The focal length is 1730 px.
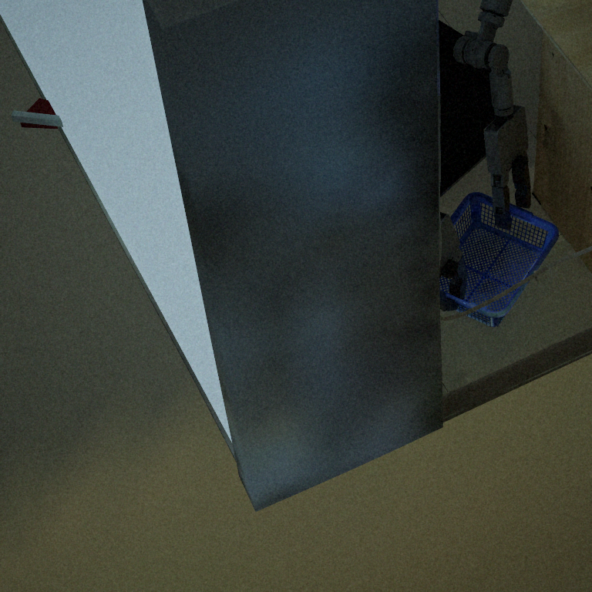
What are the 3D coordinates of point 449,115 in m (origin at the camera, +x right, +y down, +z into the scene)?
(0.396, -0.468, 4.464)

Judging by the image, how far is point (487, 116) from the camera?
4.452m

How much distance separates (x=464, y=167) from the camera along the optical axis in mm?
4513

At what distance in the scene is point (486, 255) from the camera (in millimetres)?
4502

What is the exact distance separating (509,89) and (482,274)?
0.498 meters

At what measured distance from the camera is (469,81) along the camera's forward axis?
178.26 inches

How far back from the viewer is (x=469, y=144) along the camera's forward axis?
4.558 meters

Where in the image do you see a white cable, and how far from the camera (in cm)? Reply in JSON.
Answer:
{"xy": [463, 314], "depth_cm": 392.4}

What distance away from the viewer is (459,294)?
14.176 ft

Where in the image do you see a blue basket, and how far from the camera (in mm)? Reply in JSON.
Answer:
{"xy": [474, 201], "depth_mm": 4518}

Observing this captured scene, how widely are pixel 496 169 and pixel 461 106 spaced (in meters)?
0.242

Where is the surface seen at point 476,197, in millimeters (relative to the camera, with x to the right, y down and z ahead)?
(472, -257, 4511)

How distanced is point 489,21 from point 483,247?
613mm

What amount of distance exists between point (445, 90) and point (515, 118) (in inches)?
10.12

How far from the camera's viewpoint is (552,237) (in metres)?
4.403

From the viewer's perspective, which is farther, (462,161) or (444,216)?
(462,161)

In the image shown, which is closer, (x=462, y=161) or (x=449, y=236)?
(x=449, y=236)

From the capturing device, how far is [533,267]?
4.349m
